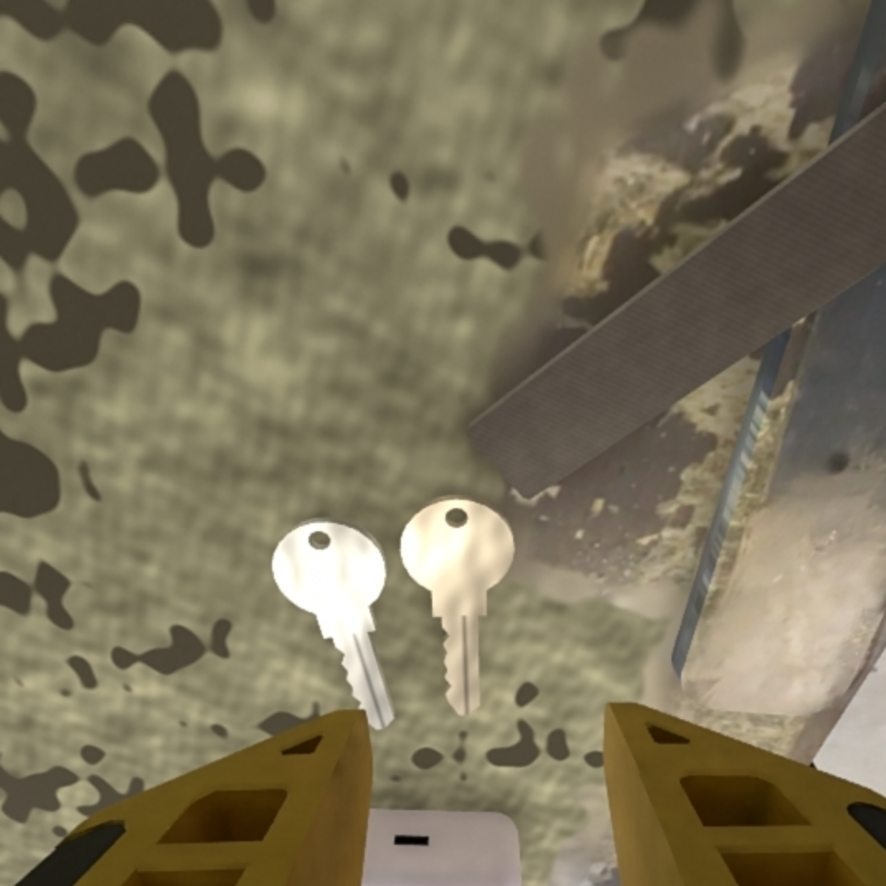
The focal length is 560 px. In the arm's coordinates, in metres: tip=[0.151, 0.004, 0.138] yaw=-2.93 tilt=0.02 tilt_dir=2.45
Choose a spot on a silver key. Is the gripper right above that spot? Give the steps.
Silver key: at (337, 579)
Going straight down, the gripper lands at: (482, 574)
Offset right in the image ≈ -0.033 m
Offset up in the image ≈ 0.000 m
Image right, in the arm's axes = (cos(yaw), sin(yaw)) = (cos(-2.93), sin(-2.93)) = (-0.978, -0.210)
Image up, in the arm's axes = (-sin(yaw), cos(yaw)) = (0.210, -0.978)
Move = offset right × image right + offset up × image up = -0.033 × (-0.978, -0.210) + 0.000 × (0.210, -0.978) = (0.032, 0.007) m
Target = tip + move = (0.151, 0.004) + (0.032, 0.007) = (0.183, 0.011) m
Distance to move = √(0.032² + 0.007²) = 0.033 m
Lined up (within 0.02 m)? 0.033 ≥ 0.02, so no
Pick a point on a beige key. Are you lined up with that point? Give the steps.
Beige key: at (452, 570)
Going straight down, the gripper lands at: (482, 574)
Offset right in the image ≈ -0.007 m
Offset up in the image ≈ 0.001 m
Image right, in the arm's axes = (cos(yaw), sin(yaw)) = (cos(-2.93), sin(-2.93)) = (-0.978, -0.210)
Image up, in the arm's axes = (-sin(yaw), cos(yaw)) = (0.210, -0.978)
Move = offset right × image right + offset up × image up = -0.007 × (-0.978, -0.210) + 0.001 × (0.210, -0.978) = (0.007, 0.000) m
Target = tip + move = (0.151, 0.004) + (0.007, 0.000) = (0.158, 0.004) m
Distance to move = √(0.007² + 0.000²) = 0.007 m
Lined up (within 0.02 m)? 0.007 < 0.02, so yes
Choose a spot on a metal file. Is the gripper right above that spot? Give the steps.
Metal file: at (870, 220)
Going straight down, the gripper lands at: (482, 574)
Offset right in the image ≈ 0.064 m
Offset up in the image ≈ 0.072 m
Image right, in the arm's axes = (cos(yaw), sin(yaw)) = (cos(-2.93), sin(-2.93)) = (-0.978, -0.210)
Image up, in the arm's axes = (-sin(yaw), cos(yaw)) = (0.210, -0.978)
Move = offset right × image right + offset up × image up = 0.064 × (-0.978, -0.210) + 0.072 × (0.210, -0.978) = (-0.047, -0.084) m
Target = tip + move = (0.151, 0.004) + (-0.047, -0.084) = (0.104, -0.080) m
Distance to move = √((-0.047)² + (-0.084)²) = 0.096 m
Lined up (within 0.02 m)? 0.096 ≥ 0.02, so no
